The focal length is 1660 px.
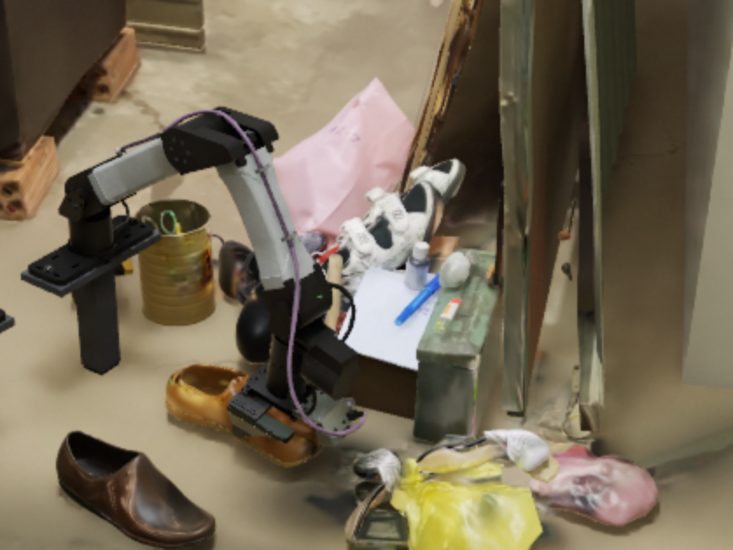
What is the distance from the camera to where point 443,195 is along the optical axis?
2634mm

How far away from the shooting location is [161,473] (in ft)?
7.400

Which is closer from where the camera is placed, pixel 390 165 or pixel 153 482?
pixel 153 482

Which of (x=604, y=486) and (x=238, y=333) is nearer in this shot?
(x=604, y=486)

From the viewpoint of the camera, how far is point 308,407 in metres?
2.303

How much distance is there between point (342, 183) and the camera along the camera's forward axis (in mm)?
2841

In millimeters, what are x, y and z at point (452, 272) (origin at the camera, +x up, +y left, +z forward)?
(4, -125, 2429)

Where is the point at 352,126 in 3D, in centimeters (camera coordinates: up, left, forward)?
(25.2, 2.4, 284.1)

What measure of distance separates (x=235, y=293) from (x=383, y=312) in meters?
0.338

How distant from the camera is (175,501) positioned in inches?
87.92

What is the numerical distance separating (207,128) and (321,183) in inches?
26.74

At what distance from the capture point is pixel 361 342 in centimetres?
244.7

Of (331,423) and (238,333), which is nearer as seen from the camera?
(331,423)

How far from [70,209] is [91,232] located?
4.9 centimetres

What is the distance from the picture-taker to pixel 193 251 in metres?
2.633

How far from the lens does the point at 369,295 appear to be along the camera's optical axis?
252.4 cm

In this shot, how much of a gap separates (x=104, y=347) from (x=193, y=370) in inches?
6.65
